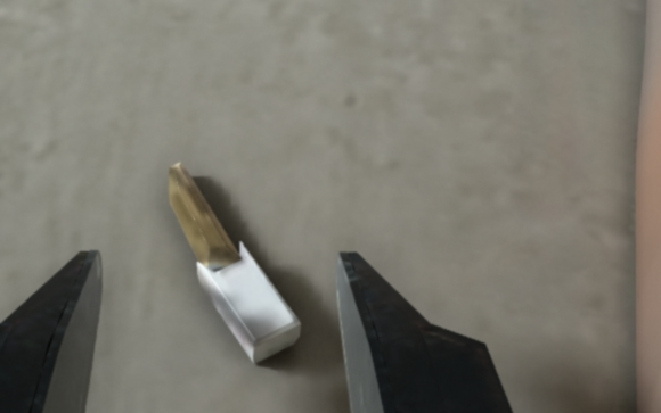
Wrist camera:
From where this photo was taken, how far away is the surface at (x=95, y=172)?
18.5cm

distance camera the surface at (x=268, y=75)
20.0cm

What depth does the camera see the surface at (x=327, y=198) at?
18.6cm

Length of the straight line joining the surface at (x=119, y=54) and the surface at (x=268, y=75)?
2.9cm

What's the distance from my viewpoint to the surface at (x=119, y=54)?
20.1cm

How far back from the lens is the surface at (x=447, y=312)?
17.6cm

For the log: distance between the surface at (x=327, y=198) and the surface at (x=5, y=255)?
5.6cm

